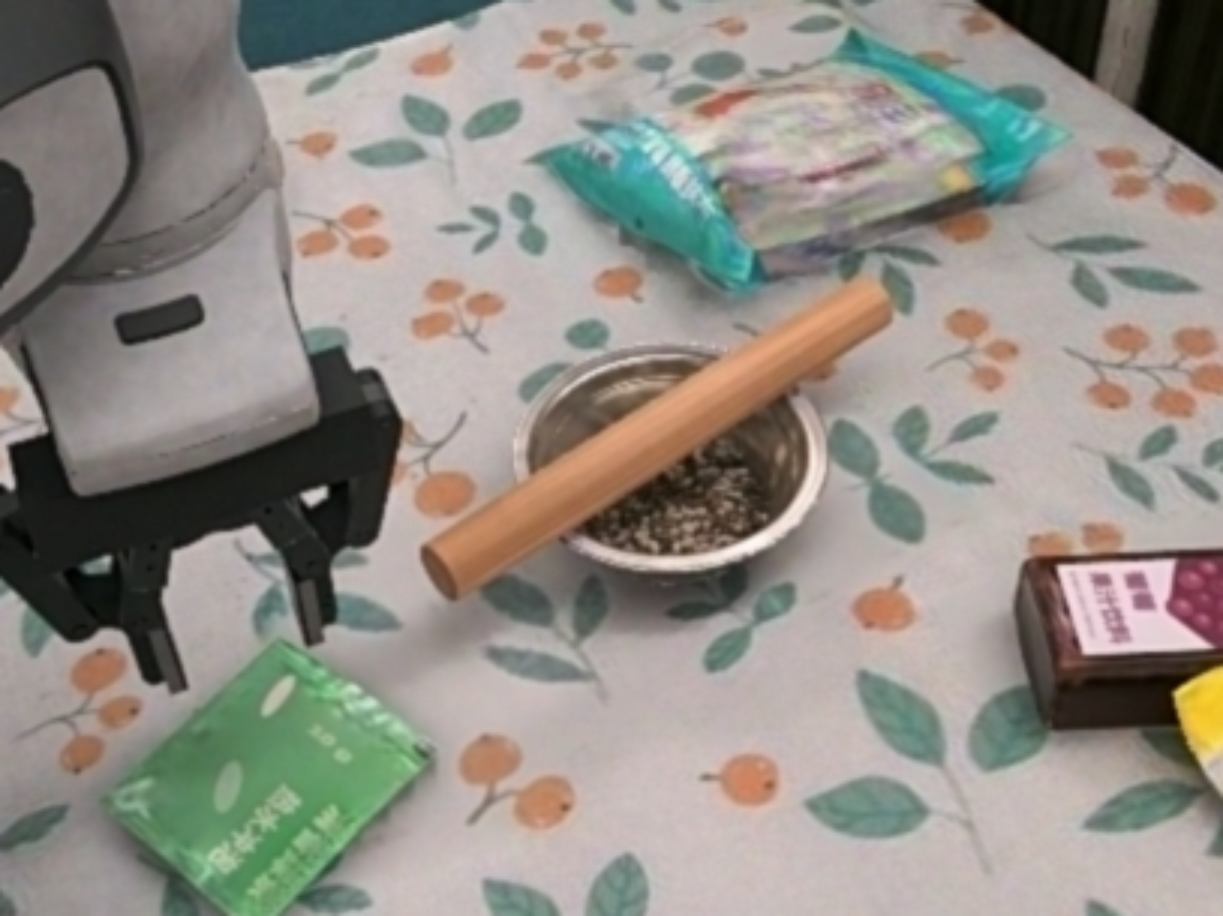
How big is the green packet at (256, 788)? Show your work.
Real size ≈ 9.8 cm
Opposite edges: (178, 870), (356, 685)
Size in the image = sqrt((356 - 178)^2 + (870 - 685)^2) = 257 px
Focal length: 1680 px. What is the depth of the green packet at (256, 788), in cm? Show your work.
Depth = focal length * real size / size in the image = 1680 * 9.8 / 257 = 64.1 cm
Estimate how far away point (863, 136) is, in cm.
88.4
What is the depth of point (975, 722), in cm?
65.5
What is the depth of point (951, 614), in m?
0.696
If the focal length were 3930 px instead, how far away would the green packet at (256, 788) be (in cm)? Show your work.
Depth = focal length * real size / size in the image = 3930 * 9.8 / 257 = 149.9 cm
